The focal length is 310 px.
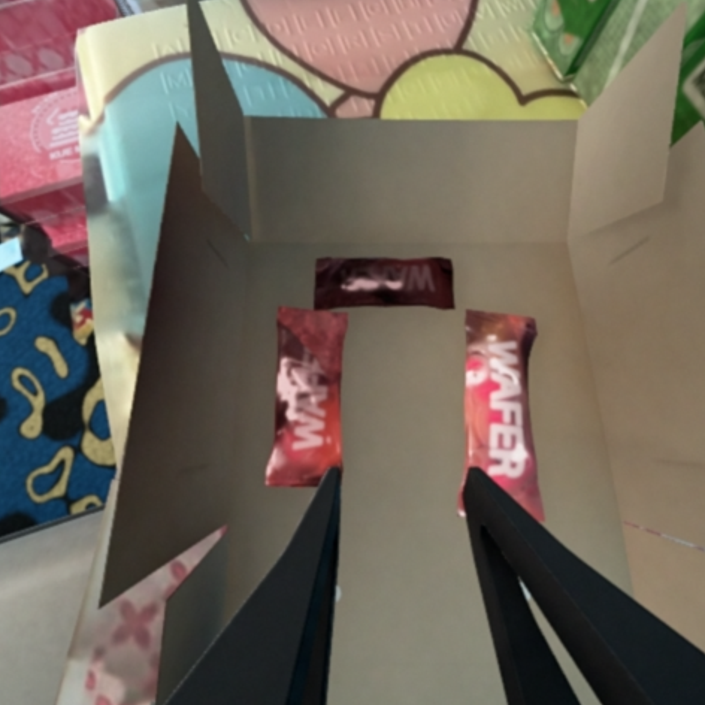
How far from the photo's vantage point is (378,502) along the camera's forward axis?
152 millimetres

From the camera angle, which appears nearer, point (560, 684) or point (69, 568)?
point (560, 684)

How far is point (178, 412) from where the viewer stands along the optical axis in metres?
0.114

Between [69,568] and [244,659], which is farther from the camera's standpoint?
[69,568]

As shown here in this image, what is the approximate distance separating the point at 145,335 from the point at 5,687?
321 millimetres

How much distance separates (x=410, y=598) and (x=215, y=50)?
0.250 m

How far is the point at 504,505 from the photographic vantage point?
0.232ft

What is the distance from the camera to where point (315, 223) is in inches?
7.38

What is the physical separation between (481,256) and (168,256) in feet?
0.527

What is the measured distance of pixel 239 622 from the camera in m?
0.045

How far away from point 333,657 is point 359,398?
0.117 m

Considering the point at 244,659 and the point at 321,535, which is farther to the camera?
the point at 321,535

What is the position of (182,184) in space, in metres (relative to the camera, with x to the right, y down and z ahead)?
(-0.062, -0.061, 0.119)

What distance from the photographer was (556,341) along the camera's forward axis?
6.68 inches

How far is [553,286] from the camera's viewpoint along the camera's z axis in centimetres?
17.9

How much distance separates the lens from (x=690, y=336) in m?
0.115

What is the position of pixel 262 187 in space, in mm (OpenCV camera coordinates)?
(-51, -94, 185)
